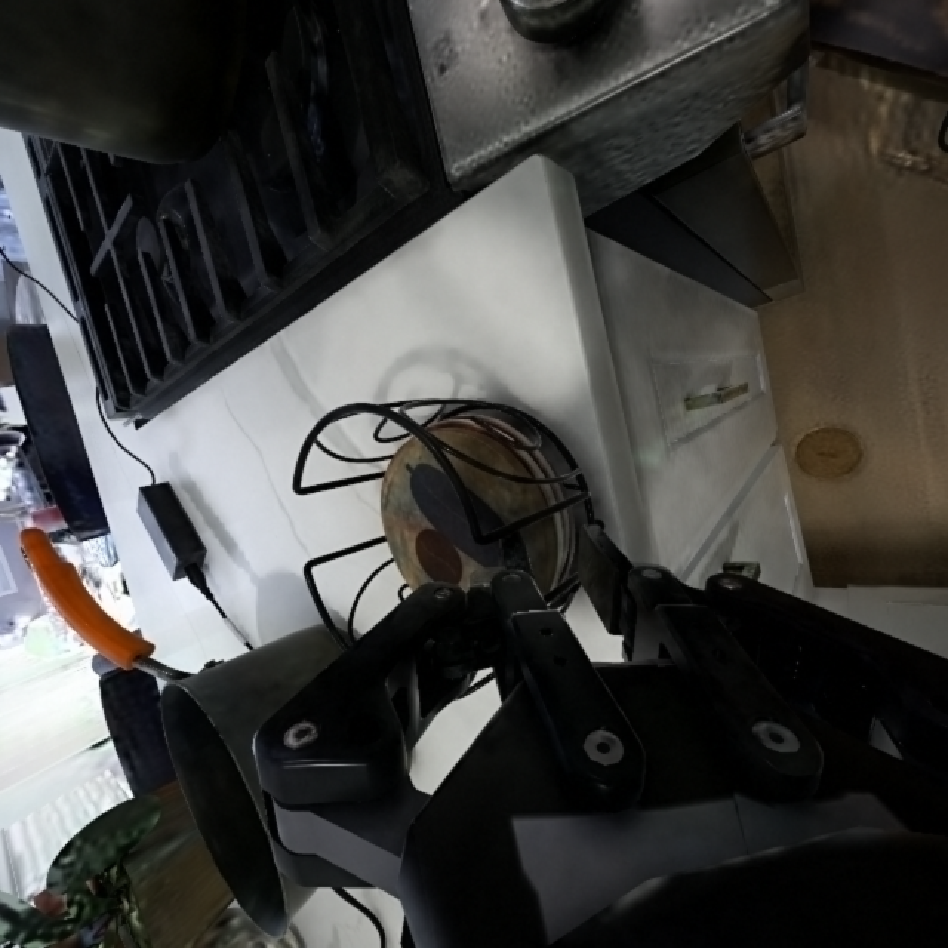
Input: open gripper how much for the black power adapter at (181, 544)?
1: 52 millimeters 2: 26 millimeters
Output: 1
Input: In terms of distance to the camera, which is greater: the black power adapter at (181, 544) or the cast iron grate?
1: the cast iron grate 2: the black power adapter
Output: 2
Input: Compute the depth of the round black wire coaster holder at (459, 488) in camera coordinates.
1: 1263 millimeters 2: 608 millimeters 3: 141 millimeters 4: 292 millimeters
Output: 3
